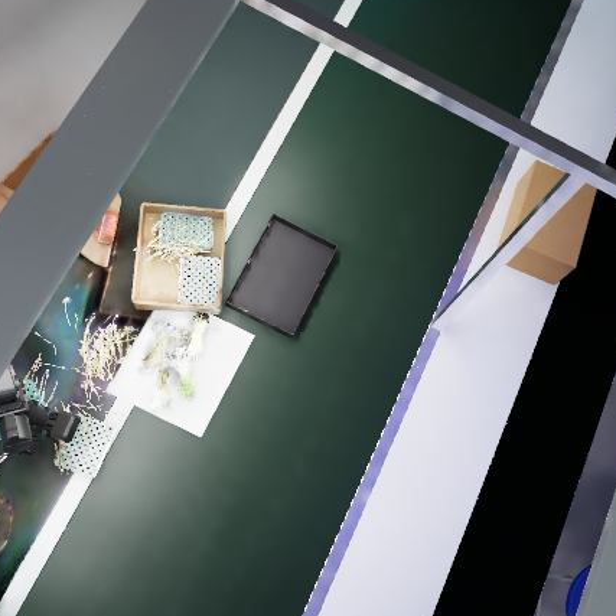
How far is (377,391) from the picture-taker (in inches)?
78.57

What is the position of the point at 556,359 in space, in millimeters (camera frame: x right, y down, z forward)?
(678, 142, 2101)

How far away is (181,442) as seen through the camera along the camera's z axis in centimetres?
188.2

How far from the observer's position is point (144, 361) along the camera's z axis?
6.291ft

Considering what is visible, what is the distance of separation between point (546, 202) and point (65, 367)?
1.167 meters

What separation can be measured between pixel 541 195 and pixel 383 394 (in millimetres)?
695

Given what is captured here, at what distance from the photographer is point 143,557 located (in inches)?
70.07

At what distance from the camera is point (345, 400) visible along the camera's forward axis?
197.6cm

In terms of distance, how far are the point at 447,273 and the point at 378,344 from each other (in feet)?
0.956

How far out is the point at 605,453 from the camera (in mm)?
2737

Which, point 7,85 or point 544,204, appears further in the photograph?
point 7,85

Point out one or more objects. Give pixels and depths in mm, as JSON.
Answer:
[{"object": "black tray", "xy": [276, 263], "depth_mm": 2072}, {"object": "circuit board", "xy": [212, 302], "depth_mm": 2002}, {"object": "light brown box", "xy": [153, 282], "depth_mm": 2005}]

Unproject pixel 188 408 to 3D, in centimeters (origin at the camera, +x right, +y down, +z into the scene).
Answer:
(-28.9, 24.6, 190.9)

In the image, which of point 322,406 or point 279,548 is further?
point 322,406

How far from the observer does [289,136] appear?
221.1cm

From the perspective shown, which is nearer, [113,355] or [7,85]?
[113,355]

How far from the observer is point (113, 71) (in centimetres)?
126.1

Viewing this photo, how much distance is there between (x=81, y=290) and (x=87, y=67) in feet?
4.252
